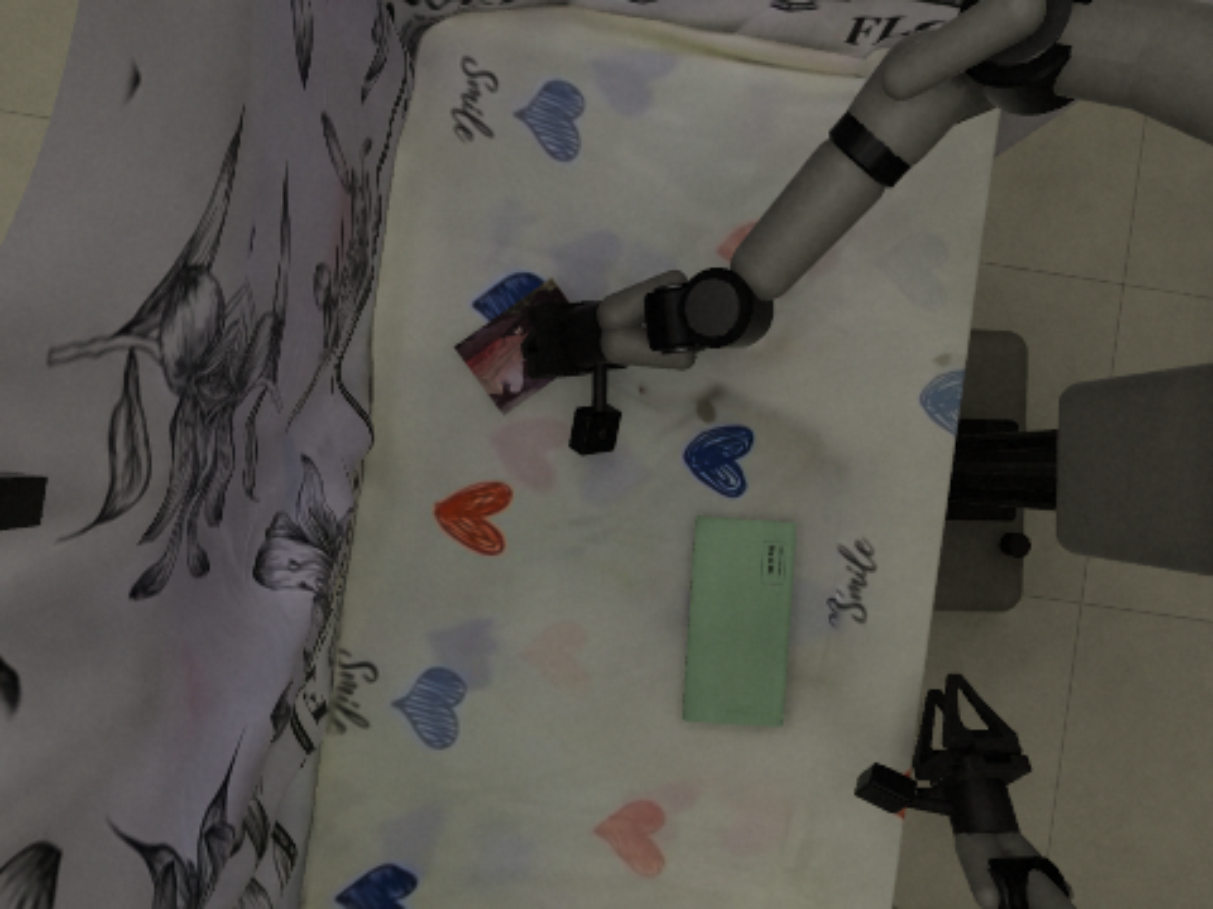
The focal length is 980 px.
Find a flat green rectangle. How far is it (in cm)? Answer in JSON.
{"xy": [731, 680], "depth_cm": 102.8}
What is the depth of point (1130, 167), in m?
1.829
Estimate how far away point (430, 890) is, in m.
1.019
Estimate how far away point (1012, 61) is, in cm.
63.8
